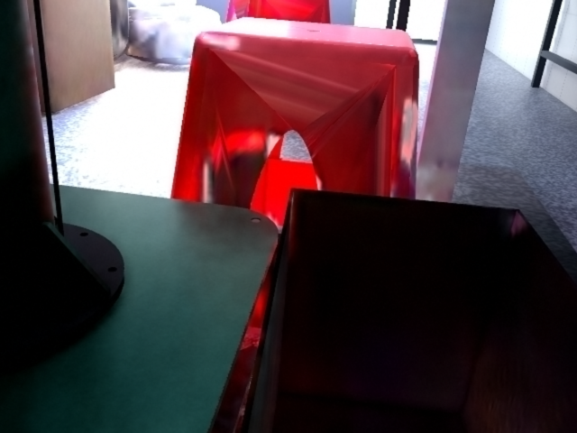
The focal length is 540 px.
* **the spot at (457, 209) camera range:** 61 centimetres
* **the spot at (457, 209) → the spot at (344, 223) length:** 13 centimetres
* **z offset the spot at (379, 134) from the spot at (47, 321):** 26 centimetres
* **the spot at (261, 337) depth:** 37 centimetres
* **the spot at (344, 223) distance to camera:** 63 centimetres
